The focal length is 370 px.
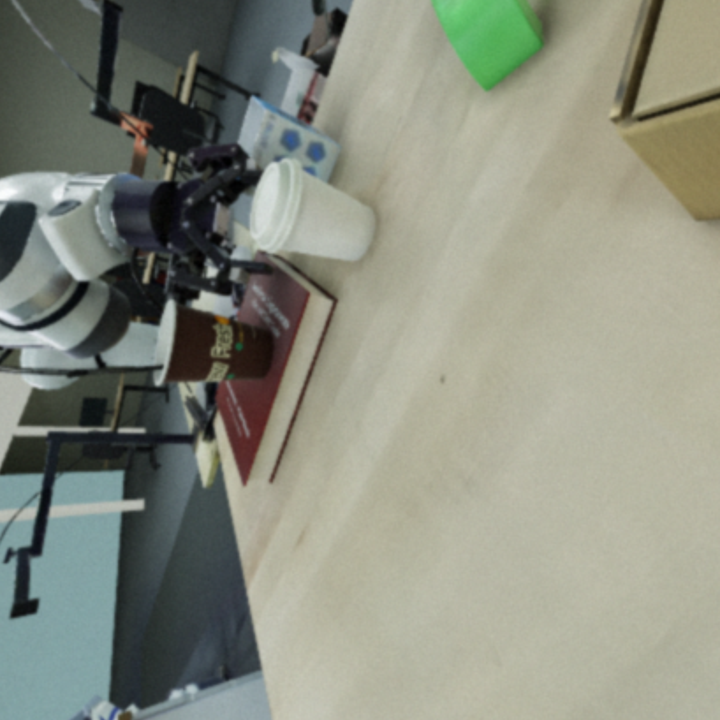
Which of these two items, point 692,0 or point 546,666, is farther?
point 546,666

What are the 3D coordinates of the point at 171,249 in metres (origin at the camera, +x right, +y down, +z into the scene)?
(-0.195, -0.115, 0.376)

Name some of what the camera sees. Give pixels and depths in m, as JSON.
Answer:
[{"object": "book", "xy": [264, 435], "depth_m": 0.425}, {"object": "white paper cup", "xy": [349, 227], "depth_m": 0.329}, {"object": "brown coffee cup", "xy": [192, 351], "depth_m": 0.355}]

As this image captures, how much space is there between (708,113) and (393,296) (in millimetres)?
228

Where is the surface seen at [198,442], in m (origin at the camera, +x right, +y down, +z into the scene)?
(-0.498, 0.253, 1.149)

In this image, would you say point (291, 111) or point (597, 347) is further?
point (291, 111)

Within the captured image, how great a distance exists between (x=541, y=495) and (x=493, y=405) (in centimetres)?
5.2

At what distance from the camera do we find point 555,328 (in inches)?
7.71

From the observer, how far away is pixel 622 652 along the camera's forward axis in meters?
0.159

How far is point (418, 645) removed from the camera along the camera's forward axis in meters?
0.247

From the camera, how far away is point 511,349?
0.216m

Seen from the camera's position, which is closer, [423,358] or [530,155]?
[530,155]

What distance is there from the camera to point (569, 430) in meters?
0.185

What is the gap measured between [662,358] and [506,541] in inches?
4.74

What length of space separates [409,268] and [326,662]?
0.339m

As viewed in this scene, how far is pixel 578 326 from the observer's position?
18.7 centimetres

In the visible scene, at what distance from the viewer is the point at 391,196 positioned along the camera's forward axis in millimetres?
330

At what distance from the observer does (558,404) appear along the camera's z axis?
190mm
